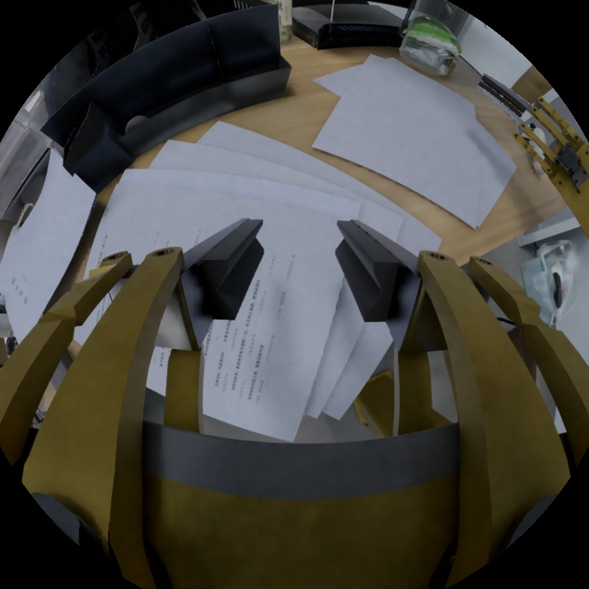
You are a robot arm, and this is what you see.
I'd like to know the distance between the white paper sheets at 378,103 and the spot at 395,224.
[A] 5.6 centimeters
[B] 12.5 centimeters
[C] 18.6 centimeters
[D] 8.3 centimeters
C

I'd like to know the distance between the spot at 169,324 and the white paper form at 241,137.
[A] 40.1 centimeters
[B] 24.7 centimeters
B

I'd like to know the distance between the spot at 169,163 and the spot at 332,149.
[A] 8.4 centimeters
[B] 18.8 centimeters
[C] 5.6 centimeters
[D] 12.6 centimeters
B

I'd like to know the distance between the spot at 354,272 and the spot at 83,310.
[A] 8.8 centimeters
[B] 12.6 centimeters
A

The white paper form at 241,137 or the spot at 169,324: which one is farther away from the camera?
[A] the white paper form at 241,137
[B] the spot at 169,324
A

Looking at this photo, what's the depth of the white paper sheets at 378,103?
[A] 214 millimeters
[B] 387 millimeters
A

